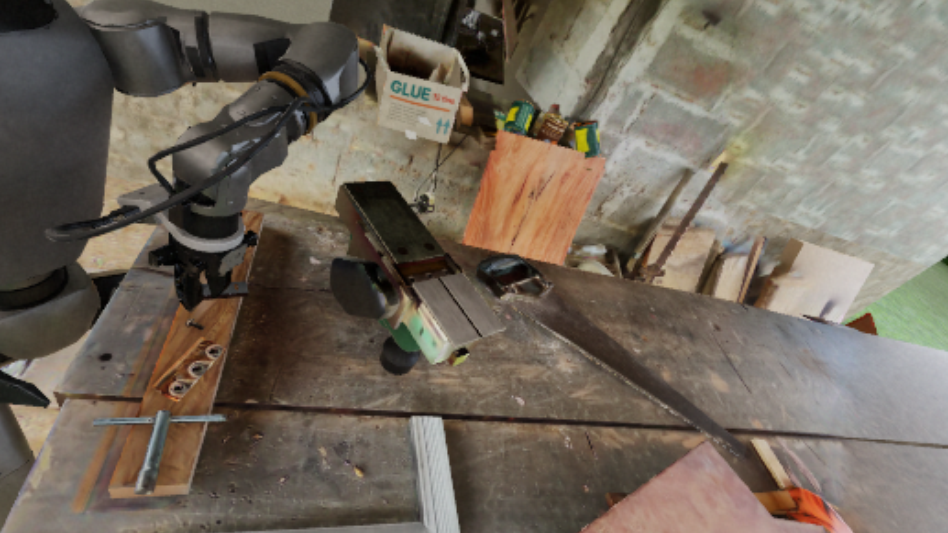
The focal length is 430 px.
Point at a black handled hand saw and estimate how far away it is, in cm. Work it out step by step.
Position in the image: (549, 312)
Opposite edges: (485, 258), (744, 452)
Size in pixels = √((744 - 485)² + (452 - 258)²) = 324 px
Real size ≈ 54.7 cm
Distance = focal length × real size / size in pixels = 430 × 54.7 / 324 = 72.6 cm
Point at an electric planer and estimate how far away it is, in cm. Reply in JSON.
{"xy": [440, 321], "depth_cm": 45.6}
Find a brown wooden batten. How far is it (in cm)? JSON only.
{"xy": [213, 310], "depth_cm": 51.9}
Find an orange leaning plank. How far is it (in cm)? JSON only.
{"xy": [516, 218], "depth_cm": 176.0}
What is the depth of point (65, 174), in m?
0.415
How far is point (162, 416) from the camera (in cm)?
40.7
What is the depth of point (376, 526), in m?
0.439
